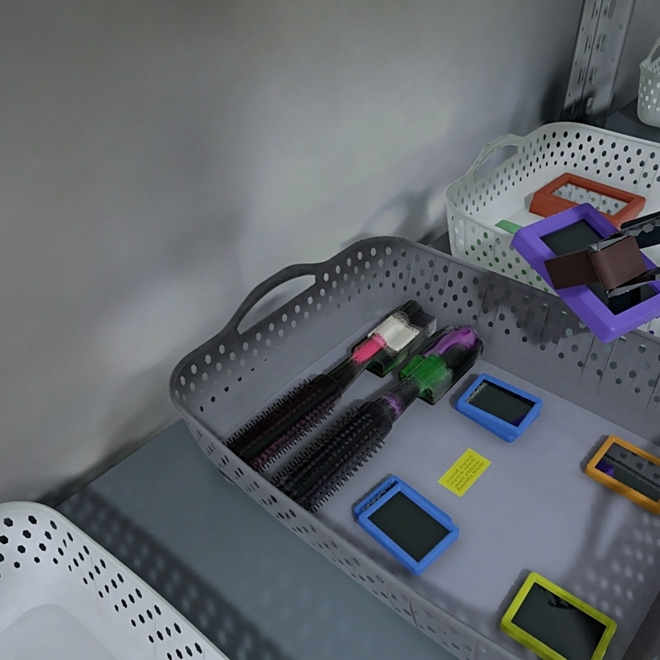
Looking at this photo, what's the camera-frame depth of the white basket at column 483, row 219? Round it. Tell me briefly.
Looks like 69 centimetres.

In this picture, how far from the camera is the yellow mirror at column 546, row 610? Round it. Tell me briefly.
Looks like 37 centimetres.

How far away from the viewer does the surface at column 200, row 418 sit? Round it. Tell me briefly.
Roughly 47 centimetres from the viewpoint.

